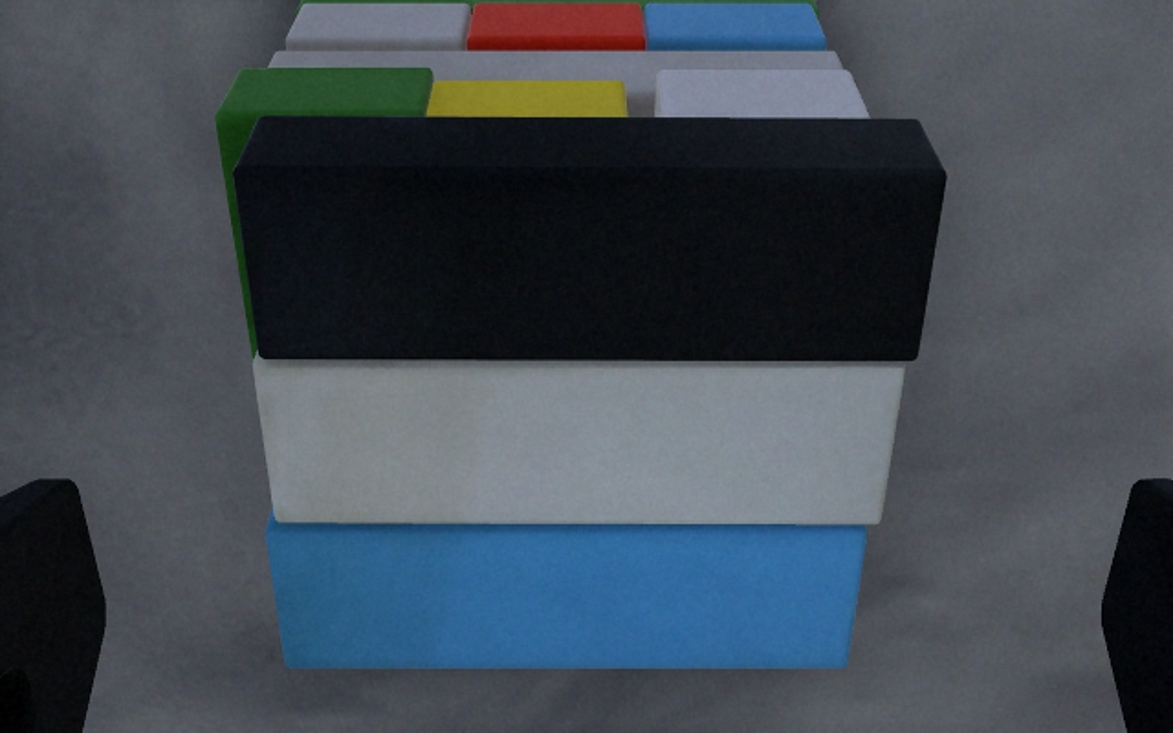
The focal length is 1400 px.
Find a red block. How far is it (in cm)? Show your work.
Position in the image: (492, 19)
Opposite edges: (469, 27), (643, 27)
Size in the image = 643 - 469 = 174 px
Actual size ≈ 1.6 cm
Distance = focal length · actual size / size in the image = 1400 · 1.6 / 174 = 12.9 cm
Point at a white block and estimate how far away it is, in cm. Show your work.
Position in the image: (765, 433)
Opposite edges: (262, 436), (892, 446)
Size in the image = √((892 - 262)² + (446 - 436)²) = 630 px
Actual size ≈ 5.1 cm
Distance = focal length · actual size / size in the image = 1400 · 5.1 / 630 = 11.3 cm
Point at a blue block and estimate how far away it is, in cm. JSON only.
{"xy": [783, 30], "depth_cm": 12.9}
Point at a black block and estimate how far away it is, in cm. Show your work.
Position in the image: (429, 228)
Opposite edges: (241, 238), (936, 238)
Size in the image = 936 - 241 = 695 px
Actual size ≈ 5.1 cm
Distance = focal length · actual size / size in the image = 1400 · 5.1 / 695 = 10.3 cm
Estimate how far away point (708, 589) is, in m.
0.122
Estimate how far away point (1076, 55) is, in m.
0.150
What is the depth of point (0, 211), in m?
0.159
